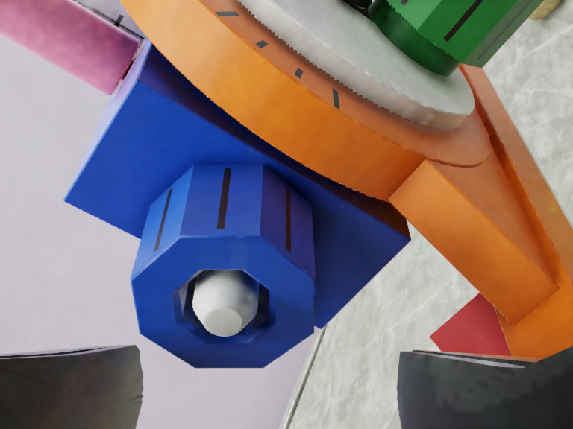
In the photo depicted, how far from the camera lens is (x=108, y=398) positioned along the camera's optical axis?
0.105 metres

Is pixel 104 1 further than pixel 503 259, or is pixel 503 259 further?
pixel 104 1

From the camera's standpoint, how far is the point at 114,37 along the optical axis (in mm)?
145

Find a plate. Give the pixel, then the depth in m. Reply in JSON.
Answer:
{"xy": [336, 27], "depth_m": 0.128}

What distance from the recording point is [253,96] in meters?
0.113

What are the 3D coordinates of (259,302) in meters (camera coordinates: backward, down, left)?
(-0.123, 0.016, 0.005)

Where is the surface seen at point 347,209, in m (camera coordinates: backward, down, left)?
(-0.130, -0.001, -0.011)

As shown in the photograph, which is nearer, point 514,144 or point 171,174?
point 171,174

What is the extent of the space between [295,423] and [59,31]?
0.443m

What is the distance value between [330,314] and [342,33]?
2.27 inches

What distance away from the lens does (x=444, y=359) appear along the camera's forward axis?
0.089 m

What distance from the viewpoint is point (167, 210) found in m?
0.118

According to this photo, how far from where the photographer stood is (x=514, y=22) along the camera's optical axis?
144mm

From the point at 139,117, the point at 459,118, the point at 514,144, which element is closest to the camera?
the point at 139,117

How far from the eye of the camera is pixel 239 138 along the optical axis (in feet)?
0.396

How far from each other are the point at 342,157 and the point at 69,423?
0.199 ft

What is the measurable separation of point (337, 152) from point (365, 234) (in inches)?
0.87

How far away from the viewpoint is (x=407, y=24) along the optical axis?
14.3cm

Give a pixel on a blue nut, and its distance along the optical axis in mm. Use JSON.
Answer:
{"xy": [274, 231], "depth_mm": 110}
